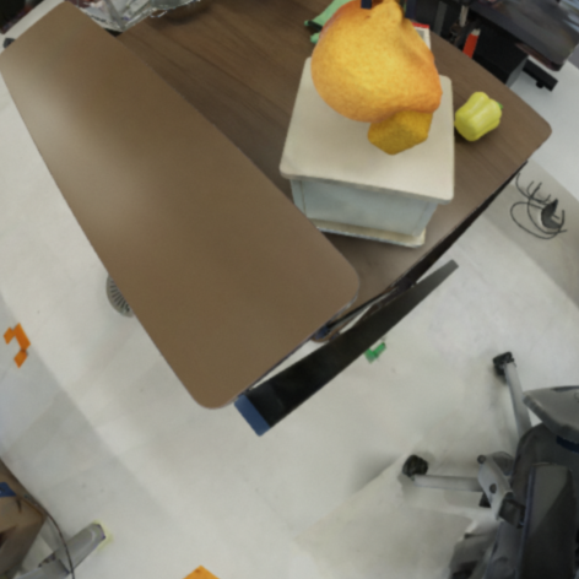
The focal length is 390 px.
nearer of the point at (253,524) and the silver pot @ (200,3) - the silver pot @ (200,3)
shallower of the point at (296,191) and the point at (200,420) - the point at (296,191)
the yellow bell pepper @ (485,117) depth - 40.1cm
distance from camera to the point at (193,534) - 97.7cm
